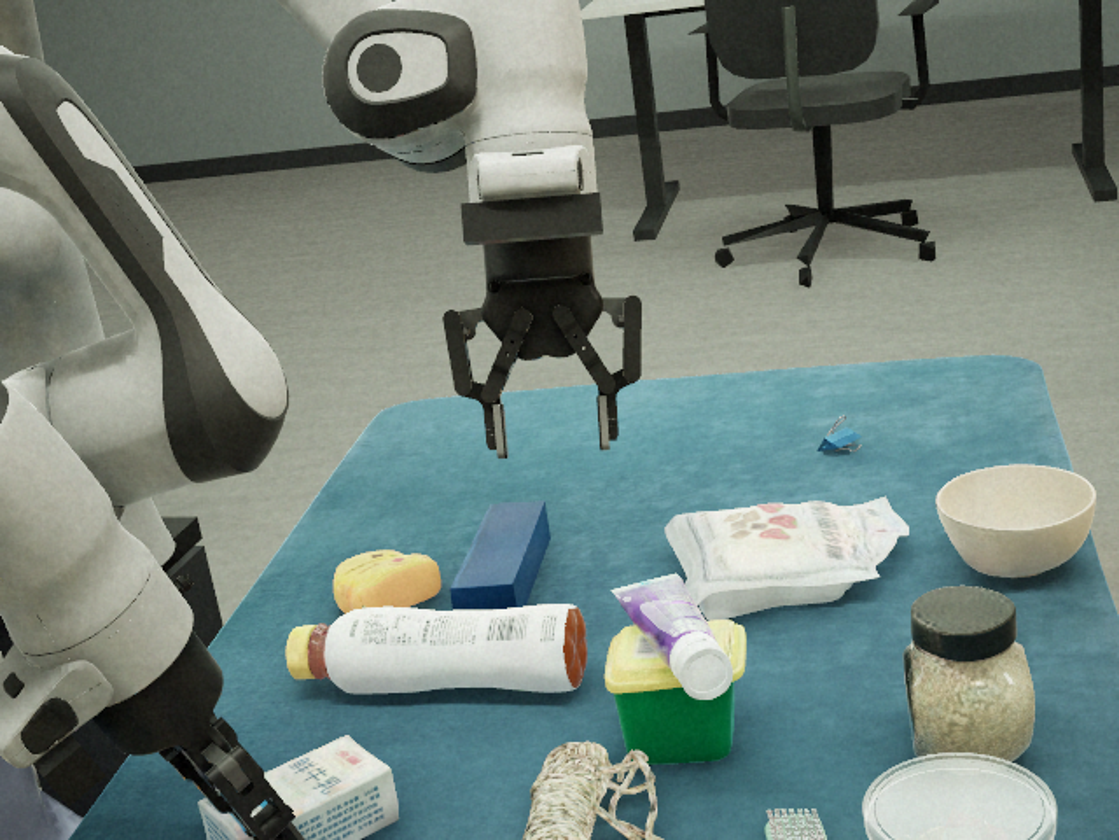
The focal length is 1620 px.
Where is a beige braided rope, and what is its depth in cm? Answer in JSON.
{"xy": [581, 779], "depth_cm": 100.1}
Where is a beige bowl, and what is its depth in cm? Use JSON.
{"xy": [1011, 510], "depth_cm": 128.8}
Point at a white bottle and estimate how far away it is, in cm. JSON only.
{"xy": [389, 662], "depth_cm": 116.8}
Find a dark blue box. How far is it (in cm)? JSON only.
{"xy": [516, 534], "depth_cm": 134.7}
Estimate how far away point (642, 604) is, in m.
1.08
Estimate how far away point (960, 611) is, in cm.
99.7
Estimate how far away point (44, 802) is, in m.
1.38
